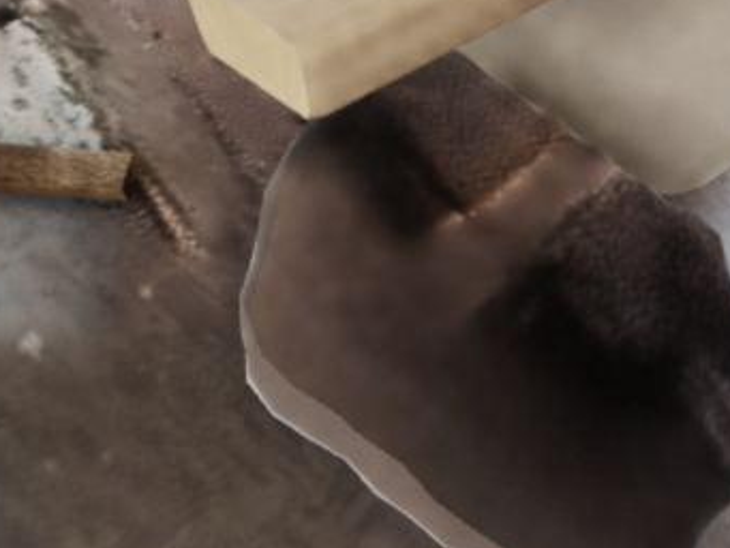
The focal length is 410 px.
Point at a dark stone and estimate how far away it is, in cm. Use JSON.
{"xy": [474, 337], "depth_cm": 7.6}
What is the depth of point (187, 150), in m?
0.135
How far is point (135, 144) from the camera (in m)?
0.132
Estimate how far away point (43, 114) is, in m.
0.129
